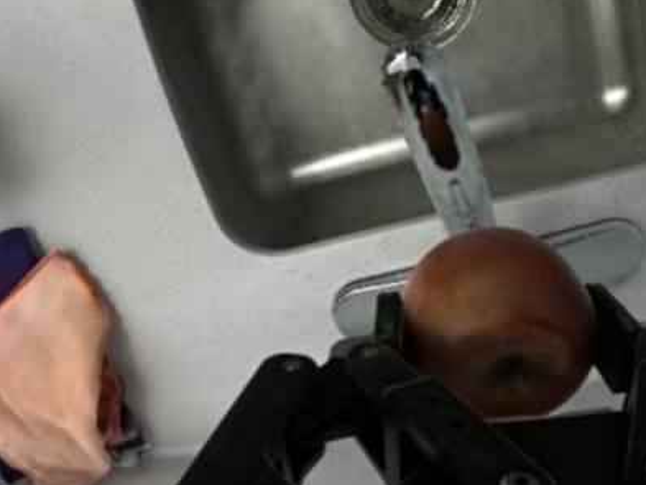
how far is the orange cloth at (17, 362) off the gripper centerline, left or right in cm? left 35.9
lateral/vertical alignment correction for the faucet spout
Answer in cm. left 1.2, then up 4.7
How much further along its pointing direction must the tool tip go to reach the level of the orange cloth at (17, 362) in cm? Just the number. 13.4
How should the TCP move vertically in its camera image, up or down, to point straight at the orange cloth at (17, 362)? down
